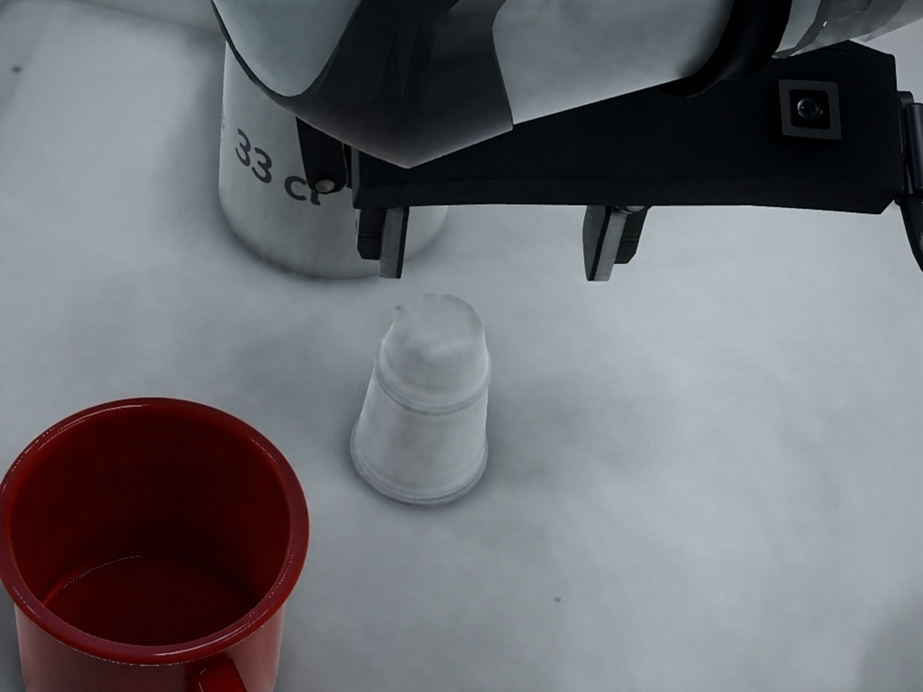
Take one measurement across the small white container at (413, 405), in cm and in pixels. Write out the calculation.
Physical span ≈ 3.9 cm
Edge pixels: (366, 396), (487, 401)
Span in pixels = √((487 − 366)² + (401 − 396)²) = 121 px
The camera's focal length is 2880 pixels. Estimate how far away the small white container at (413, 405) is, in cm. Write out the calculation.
Distance from the camera = focal length × physical span / span in pixels = 2880 × 3.9 / 121 = 92.8 cm
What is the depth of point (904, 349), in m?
1.00
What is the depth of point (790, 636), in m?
0.93
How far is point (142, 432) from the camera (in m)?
0.87
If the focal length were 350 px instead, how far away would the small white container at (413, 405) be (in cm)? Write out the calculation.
Distance from the camera = focal length × physical span / span in pixels = 350 × 3.9 / 121 = 11.3 cm
